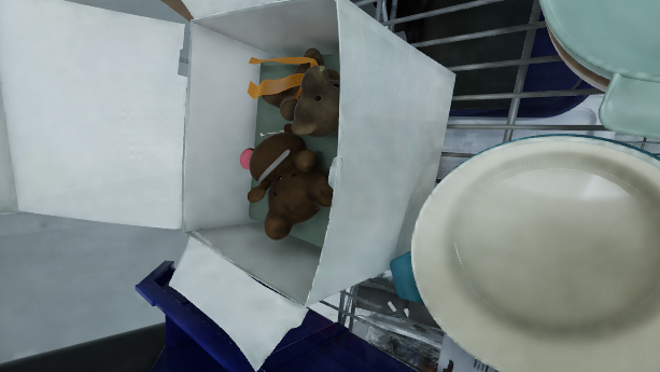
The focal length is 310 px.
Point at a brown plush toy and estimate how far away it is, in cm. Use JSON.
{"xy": [289, 190], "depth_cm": 19.6}
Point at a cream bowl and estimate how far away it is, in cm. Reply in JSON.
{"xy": [544, 272], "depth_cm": 20.0}
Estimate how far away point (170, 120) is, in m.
0.217
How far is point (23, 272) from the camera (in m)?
0.785
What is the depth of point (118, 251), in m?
0.943
